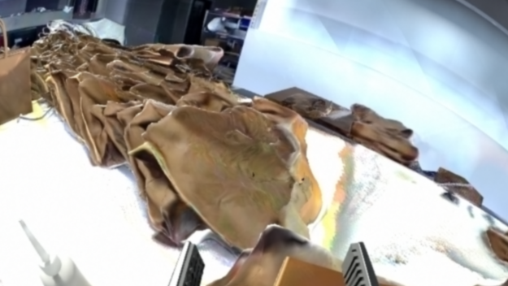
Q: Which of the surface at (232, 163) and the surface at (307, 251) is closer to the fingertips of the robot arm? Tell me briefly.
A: The nearer one: the surface at (307, 251).
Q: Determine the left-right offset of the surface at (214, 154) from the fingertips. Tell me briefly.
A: 11.5 cm to the left or so.
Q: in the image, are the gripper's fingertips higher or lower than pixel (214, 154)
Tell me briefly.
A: The gripper's fingertips are lower in the image.
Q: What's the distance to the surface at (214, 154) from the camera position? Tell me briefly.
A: About 39.6 cm from the camera.
